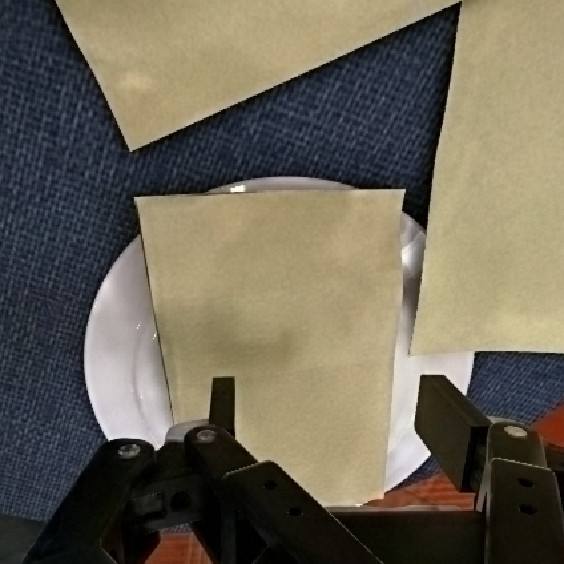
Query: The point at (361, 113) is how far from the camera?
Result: Approx. 214mm.
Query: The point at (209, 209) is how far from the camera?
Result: Approx. 196mm.
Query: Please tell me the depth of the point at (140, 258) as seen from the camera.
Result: Approx. 216mm.
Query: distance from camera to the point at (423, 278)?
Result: Approx. 222mm.
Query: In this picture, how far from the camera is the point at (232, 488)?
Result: Approx. 94mm.
